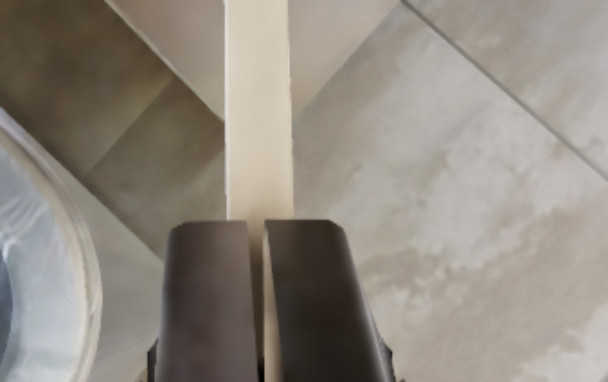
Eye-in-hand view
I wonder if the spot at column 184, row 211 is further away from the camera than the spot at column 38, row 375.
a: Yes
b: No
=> a
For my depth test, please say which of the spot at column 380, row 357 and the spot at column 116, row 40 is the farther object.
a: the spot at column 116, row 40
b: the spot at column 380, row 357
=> a
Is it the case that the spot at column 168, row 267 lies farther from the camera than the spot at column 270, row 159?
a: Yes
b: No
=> b
